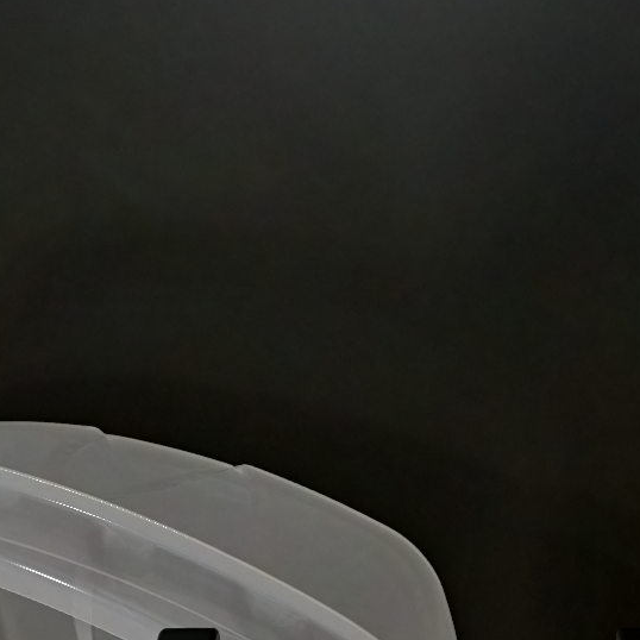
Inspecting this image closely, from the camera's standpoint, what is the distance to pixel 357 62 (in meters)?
0.15

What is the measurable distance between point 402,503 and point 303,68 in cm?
8.2

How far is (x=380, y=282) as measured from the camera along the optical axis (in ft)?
0.54

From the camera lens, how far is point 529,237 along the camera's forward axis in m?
0.15

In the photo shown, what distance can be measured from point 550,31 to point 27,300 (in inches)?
4.60

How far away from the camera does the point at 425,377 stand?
0.17 m

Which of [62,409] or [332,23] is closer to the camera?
[332,23]

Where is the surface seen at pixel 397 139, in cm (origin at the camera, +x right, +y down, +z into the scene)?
(1.2, -2.8, 15.2)

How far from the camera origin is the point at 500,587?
18.5cm

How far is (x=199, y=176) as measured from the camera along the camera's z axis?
17.0cm

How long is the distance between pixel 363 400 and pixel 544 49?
2.79 inches

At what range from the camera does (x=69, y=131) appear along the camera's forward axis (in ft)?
0.58

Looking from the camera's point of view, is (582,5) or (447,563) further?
(447,563)

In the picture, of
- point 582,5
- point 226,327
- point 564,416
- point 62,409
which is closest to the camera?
point 582,5

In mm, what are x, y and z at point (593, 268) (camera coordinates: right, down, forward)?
(42, -8, 149)

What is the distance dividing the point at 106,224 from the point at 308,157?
0.147 ft

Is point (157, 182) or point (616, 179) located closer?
point (616, 179)

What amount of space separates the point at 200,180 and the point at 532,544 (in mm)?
87

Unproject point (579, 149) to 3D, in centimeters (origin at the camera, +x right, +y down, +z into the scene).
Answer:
(3.8, -2.5, 14.1)

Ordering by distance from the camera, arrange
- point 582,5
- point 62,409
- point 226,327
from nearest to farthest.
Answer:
point 582,5 → point 226,327 → point 62,409

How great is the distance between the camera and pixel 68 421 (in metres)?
0.21

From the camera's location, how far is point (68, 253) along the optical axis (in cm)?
19.0
